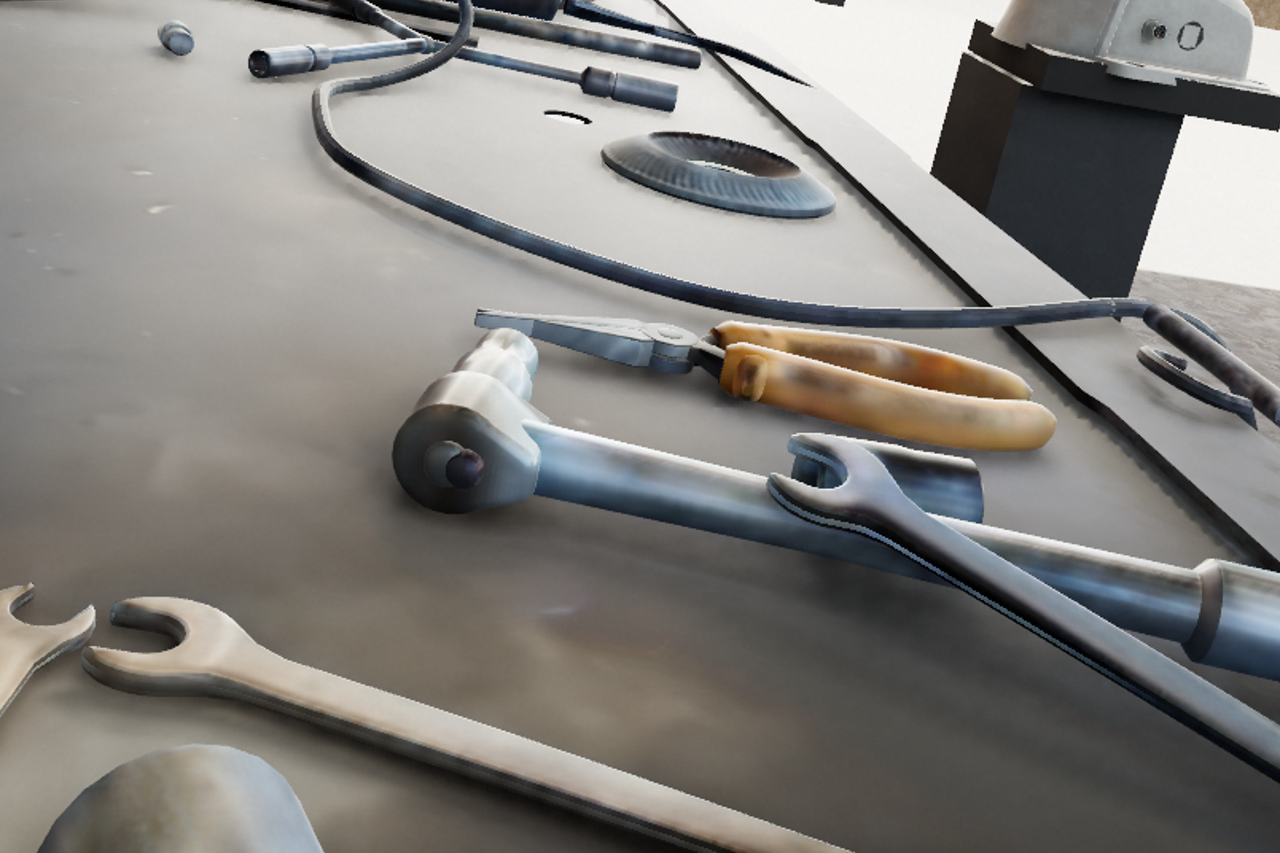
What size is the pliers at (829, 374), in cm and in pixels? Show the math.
True span ≈ 14.3 cm
Endpoints: (569, 316), (1056, 425)
Span in the image = √((1056 - 569)² + (425 - 316)²) = 499 px
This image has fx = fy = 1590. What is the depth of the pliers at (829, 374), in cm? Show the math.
Distance = focal length · true span / span in the image = 1590 · 14.3 / 499 = 45.6 cm
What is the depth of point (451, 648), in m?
0.293
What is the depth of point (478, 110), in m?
0.758
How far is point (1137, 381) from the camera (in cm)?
52.5
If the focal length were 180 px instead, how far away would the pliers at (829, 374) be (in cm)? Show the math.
Distance = focal length · true span / span in the image = 180 · 14.3 / 499 = 5.2 cm
